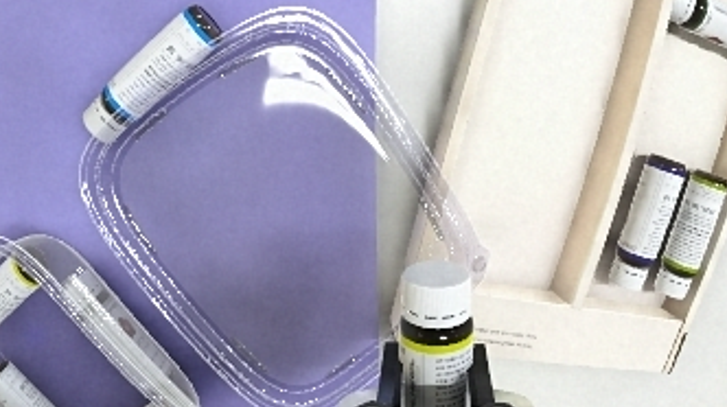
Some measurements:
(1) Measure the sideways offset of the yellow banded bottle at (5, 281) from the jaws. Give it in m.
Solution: 0.232 m to the left.
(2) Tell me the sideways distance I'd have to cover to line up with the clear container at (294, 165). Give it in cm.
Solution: 6.1 cm to the left.
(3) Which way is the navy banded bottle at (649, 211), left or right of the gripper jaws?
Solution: Right.
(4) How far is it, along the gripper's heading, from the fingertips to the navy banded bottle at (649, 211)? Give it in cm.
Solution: About 11.0 cm.
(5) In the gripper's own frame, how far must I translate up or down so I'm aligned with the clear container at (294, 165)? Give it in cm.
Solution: 5.8 cm up.
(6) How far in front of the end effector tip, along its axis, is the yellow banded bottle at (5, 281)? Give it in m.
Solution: About 0.046 m.
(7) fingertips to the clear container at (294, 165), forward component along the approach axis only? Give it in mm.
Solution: About 65 mm.
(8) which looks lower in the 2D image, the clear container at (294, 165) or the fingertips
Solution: The fingertips.
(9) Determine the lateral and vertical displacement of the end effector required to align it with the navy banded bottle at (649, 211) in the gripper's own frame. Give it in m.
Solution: 0.119 m to the right / 0.024 m up.
